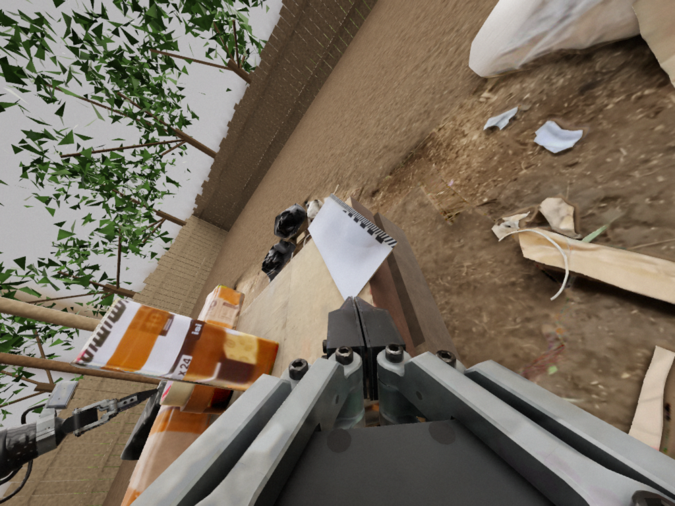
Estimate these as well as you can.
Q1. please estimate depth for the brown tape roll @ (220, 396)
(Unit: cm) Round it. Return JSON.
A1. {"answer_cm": 56}

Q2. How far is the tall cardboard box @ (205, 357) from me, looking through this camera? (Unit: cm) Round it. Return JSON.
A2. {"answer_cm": 40}

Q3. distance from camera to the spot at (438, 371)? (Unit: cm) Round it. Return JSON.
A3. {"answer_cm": 5}

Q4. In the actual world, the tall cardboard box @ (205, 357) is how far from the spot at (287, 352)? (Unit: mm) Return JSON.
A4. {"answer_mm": 141}

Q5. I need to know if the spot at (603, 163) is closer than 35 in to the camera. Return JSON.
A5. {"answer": true}

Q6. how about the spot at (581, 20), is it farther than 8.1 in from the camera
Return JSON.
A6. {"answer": true}

